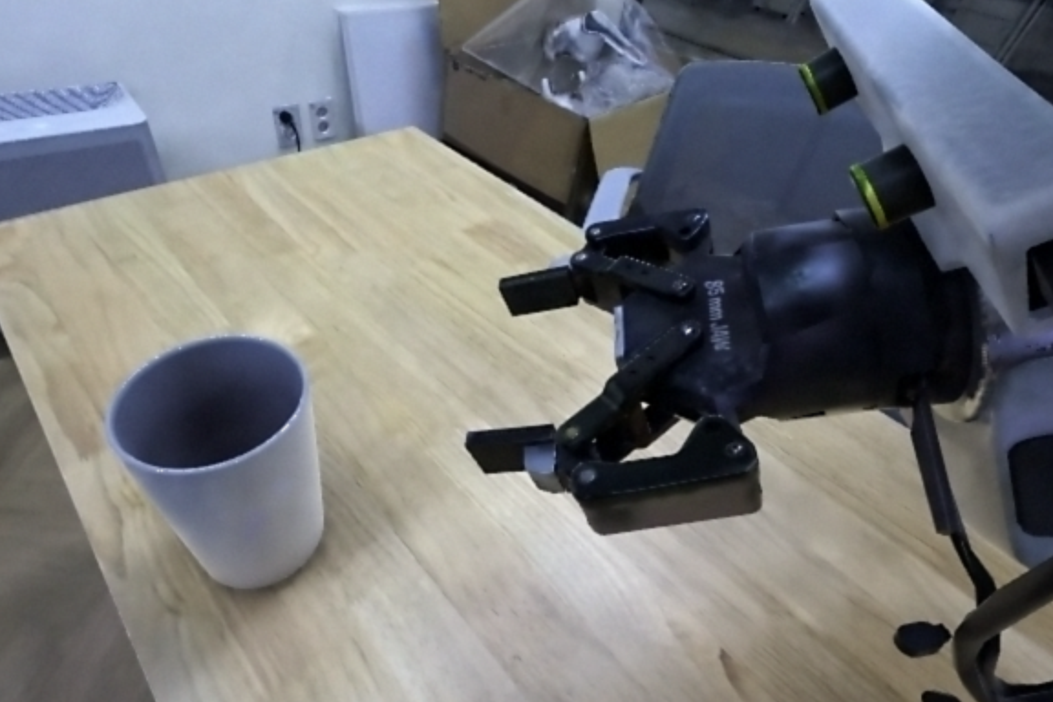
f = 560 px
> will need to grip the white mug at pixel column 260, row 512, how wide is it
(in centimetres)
8.2 cm or so.
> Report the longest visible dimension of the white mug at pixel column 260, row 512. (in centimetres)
Probably 13.7 cm.
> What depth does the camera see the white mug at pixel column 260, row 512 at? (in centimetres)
Approximately 26.9 cm.
